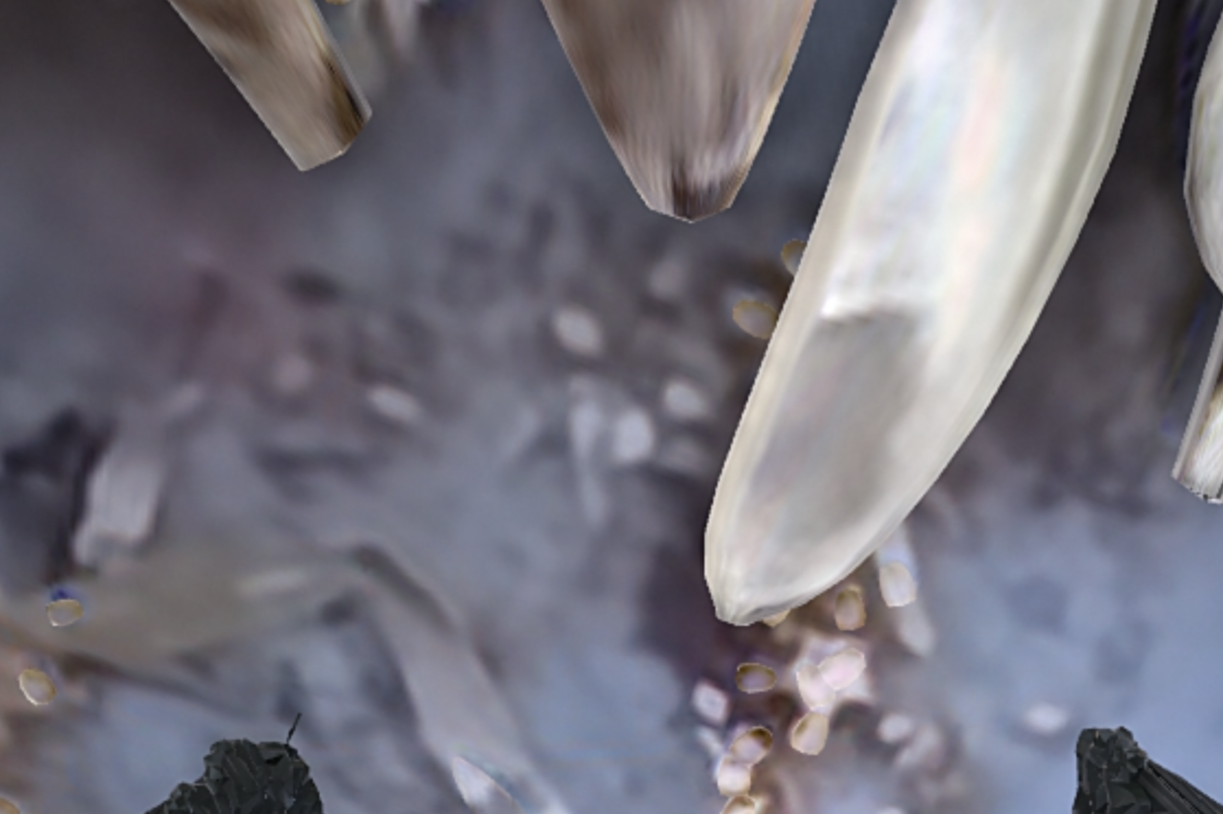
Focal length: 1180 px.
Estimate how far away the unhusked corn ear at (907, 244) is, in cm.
19.3
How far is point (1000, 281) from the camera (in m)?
0.187
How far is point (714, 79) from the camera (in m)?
0.183
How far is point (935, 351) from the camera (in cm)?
19.0
